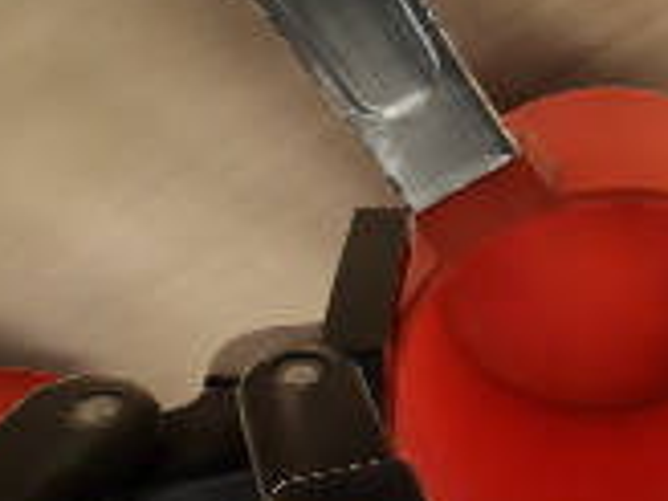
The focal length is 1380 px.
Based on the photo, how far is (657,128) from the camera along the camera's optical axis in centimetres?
15.8

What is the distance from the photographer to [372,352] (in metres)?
0.147

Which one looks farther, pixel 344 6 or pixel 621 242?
pixel 621 242

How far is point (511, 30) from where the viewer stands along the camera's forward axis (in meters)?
0.174

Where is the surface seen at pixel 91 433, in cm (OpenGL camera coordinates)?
(-2.1, -1.6, -13.2)

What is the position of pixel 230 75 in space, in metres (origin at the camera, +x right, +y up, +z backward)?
(-0.013, 0.022, -0.179)

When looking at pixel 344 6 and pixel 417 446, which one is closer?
pixel 344 6

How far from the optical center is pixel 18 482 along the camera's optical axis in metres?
0.126

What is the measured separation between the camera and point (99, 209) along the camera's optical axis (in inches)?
7.60

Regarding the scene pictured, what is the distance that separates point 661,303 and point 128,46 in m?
0.077

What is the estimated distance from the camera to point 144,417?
134 millimetres

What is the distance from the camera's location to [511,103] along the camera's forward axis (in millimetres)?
182

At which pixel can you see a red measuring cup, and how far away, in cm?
(580, 299), 18.6 cm

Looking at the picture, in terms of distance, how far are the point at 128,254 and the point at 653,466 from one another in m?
0.077

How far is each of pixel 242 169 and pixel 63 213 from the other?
2.5 centimetres

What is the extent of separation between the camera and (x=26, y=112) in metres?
0.182

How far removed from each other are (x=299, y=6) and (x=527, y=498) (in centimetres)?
7.2
